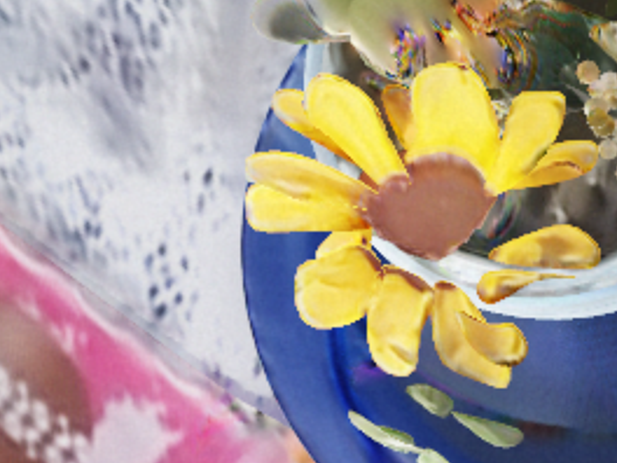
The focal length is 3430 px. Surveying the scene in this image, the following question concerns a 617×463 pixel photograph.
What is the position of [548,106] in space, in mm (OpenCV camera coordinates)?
(54, -28, 771)

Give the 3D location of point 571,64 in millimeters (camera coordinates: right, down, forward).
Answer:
(64, -40, 830)

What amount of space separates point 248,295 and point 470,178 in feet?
0.502

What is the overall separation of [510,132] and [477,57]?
6.8 centimetres

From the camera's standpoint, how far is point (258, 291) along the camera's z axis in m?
0.929

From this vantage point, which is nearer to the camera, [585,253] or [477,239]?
[585,253]

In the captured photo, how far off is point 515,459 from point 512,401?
16 millimetres

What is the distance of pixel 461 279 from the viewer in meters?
0.866

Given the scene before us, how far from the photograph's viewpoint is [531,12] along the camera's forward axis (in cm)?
82.8

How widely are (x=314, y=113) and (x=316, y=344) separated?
5.99 inches

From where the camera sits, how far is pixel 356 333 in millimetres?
933

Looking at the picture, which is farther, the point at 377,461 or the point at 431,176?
the point at 377,461

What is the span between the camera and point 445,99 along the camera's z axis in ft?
2.561

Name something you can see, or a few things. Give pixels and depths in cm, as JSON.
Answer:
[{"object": "flower pot", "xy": [566, 3], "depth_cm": 82.4}]

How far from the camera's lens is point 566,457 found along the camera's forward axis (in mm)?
919

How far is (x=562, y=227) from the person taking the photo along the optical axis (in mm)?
776

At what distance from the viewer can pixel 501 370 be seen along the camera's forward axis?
810mm

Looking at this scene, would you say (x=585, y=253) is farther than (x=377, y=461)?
No
